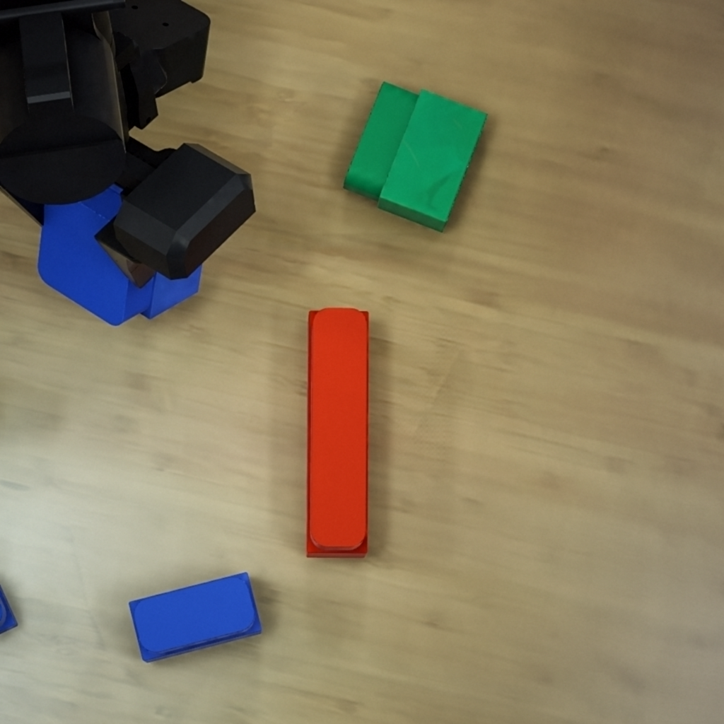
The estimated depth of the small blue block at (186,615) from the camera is one hundred forty-four centimetres.
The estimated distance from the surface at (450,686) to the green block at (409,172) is twenty-seven centimetres.
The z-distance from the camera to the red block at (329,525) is one hundred forty-five centimetres.
